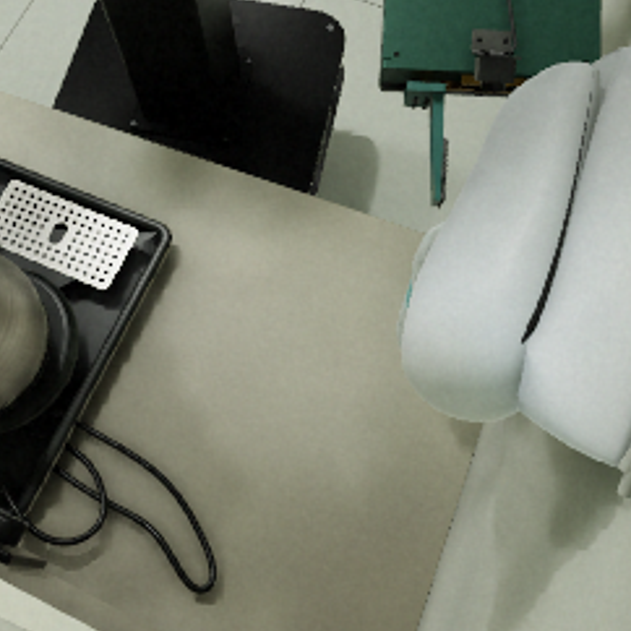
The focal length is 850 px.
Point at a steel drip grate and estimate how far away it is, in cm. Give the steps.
Location: (56, 212)
Endpoints: (44, 265), (71, 203)
Size in pixels = sqrt((71 - 44)^2 + (265 - 203)^2) = 68 px
Real size ≈ 7.0 cm
Depth = focal length * real size / size in pixels = 850 * 7.0 / 68 = 87.5 cm
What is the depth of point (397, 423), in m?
0.80
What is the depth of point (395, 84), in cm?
61.7
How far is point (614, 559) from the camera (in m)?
0.27
